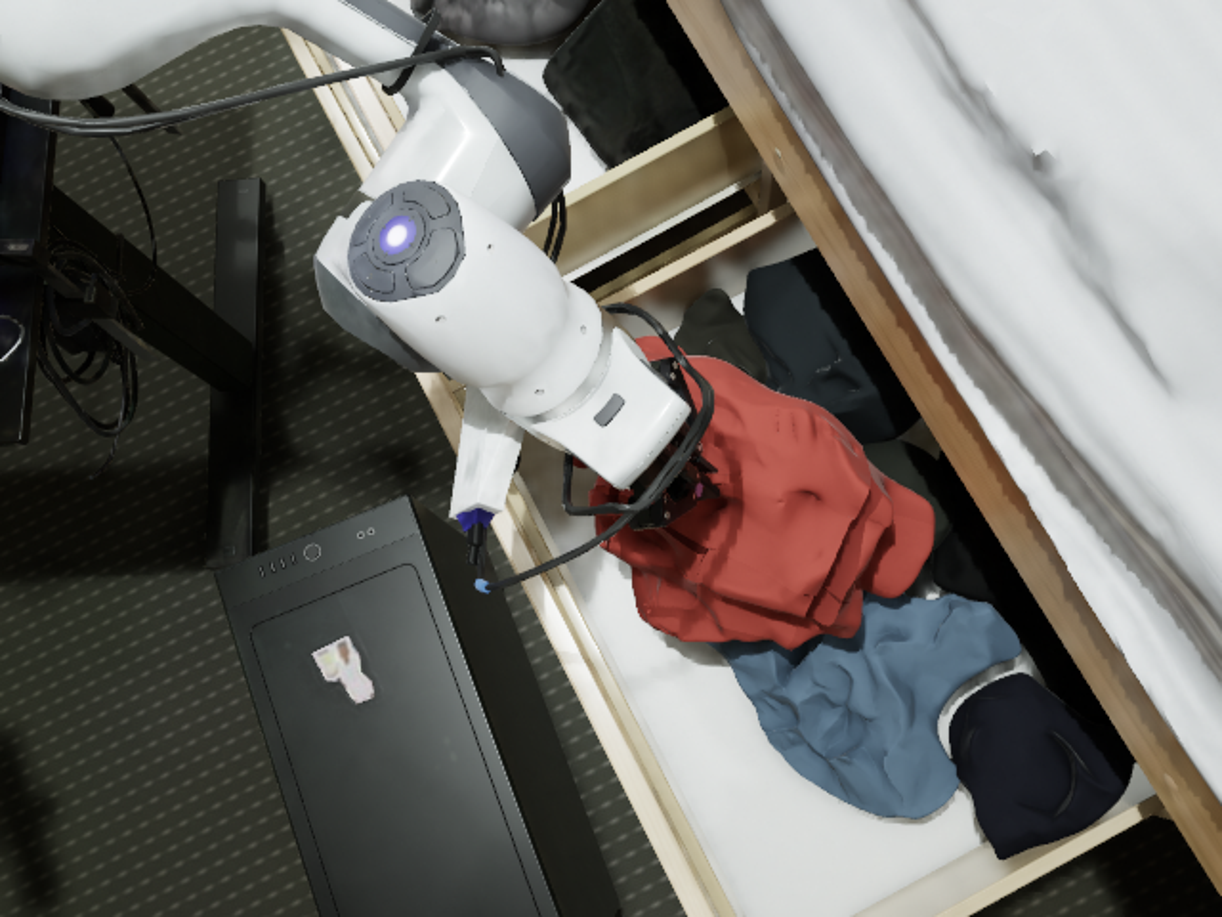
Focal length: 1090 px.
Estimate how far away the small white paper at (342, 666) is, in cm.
118.9
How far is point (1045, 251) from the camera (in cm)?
55.0
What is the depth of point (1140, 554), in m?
0.61
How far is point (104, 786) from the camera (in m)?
1.63
